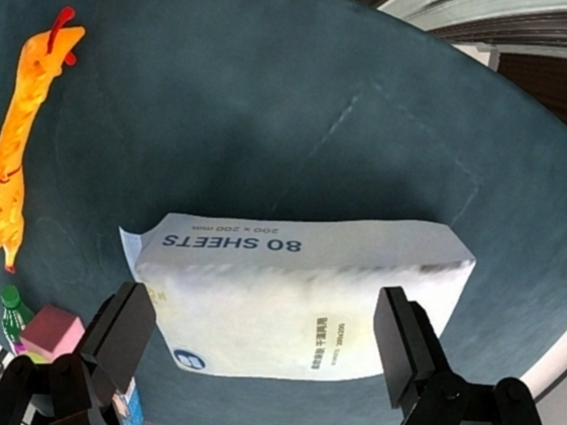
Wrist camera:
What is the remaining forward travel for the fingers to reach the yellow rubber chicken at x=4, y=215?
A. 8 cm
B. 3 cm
A
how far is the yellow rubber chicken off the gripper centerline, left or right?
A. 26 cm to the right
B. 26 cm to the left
B
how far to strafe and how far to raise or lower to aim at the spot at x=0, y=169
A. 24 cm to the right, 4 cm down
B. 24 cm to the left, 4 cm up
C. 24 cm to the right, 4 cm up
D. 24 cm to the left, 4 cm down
B
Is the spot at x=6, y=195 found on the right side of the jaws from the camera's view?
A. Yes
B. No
B
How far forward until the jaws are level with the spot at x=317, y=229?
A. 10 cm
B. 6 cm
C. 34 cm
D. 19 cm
A
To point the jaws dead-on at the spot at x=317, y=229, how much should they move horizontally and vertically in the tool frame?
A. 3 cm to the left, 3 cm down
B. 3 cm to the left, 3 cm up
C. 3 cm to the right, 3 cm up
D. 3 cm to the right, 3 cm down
D
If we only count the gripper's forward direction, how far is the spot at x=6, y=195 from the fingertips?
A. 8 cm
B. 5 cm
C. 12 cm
A
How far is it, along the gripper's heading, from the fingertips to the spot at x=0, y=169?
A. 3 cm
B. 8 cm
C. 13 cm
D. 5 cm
B
